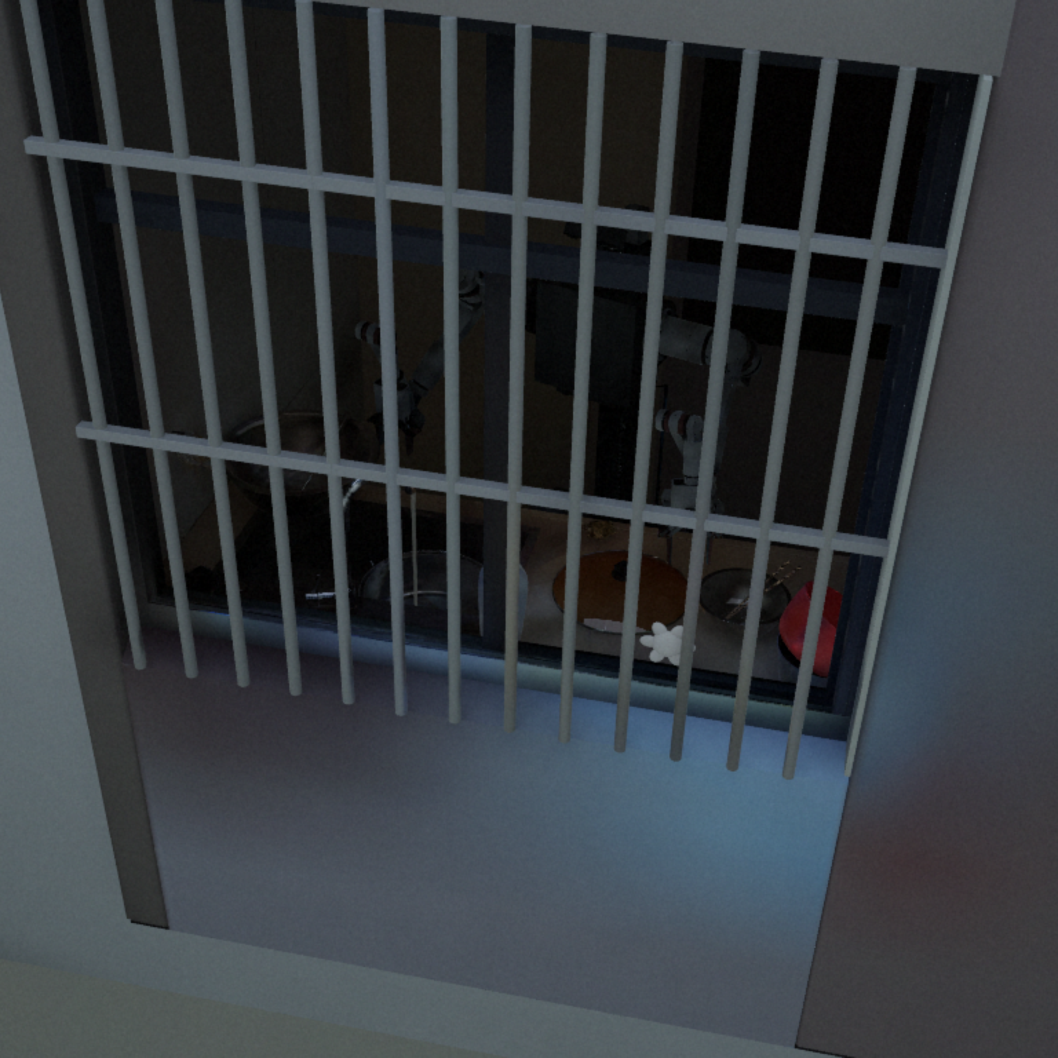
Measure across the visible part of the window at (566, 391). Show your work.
Real span: about 147.8 cm
Edges: (78, 338), (921, 431)
Span in the image = sqrt((921 - 78)^2 + (431 - 338)^2) = 848 px
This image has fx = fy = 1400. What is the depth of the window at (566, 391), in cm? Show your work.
Depth = focal length * real span / span in the image = 1400 * 147.8 / 848 = 244.0 cm
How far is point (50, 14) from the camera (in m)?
2.174
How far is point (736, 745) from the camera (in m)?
2.633
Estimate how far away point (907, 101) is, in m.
1.943
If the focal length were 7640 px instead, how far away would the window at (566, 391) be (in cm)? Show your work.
Depth = focal length * real span / span in the image = 7640 * 147.8 / 848 = 1331.6 cm
